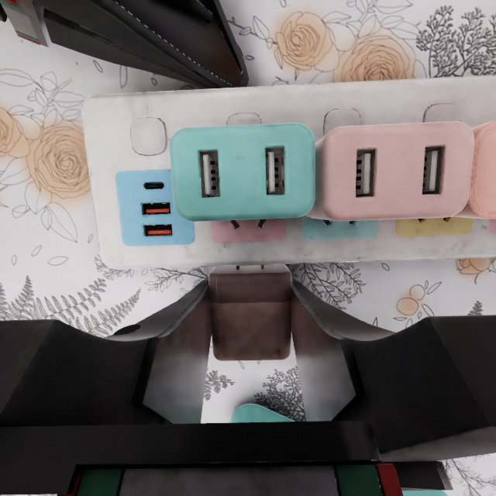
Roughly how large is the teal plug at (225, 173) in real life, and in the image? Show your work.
True size ≈ 3.9 cm
Opposite edges: (171, 176), (315, 169)
Size in pixels = √((315 − 171)² + (176 − 169)²) = 144 px
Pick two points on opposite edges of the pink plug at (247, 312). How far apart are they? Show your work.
True size ≈ 4.0 cm
Opposite edges: (210, 313), (291, 312)
Size in pixels = √((291 − 210)² + (313 − 312)²) = 81 px
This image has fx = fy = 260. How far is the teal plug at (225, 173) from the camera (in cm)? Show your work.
Depth = focal length × true size ÷ size in pixels = 260 × 3.9 ÷ 144 = 7.0 cm
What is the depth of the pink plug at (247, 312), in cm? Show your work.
Depth = focal length × true size ÷ size in pixels = 260 × 4.0 ÷ 81 = 12.8 cm
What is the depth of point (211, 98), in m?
0.111
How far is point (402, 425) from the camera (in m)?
0.040
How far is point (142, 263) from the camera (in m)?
0.123
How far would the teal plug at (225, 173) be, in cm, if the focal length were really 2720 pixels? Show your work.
Depth = focal length × true size ÷ size in pixels = 2720 × 3.9 ÷ 144 = 73.7 cm
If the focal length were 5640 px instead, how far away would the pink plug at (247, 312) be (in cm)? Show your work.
Depth = focal length × true size ÷ size in pixels = 5640 × 4.0 ÷ 81 = 278.5 cm
